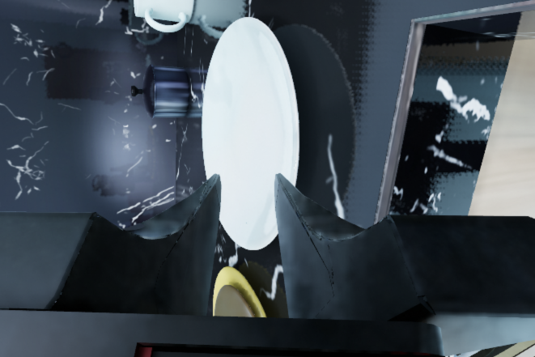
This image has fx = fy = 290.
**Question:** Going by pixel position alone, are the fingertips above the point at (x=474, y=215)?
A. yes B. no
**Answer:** A.

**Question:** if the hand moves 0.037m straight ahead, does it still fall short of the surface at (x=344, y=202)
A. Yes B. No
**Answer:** B.

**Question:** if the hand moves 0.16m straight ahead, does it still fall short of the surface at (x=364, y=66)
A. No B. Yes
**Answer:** A.

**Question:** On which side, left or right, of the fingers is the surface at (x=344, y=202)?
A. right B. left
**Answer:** A.

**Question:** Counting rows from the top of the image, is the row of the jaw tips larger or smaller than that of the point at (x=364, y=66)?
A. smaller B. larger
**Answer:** B.

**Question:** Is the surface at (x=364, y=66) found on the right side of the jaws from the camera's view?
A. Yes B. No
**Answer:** A.

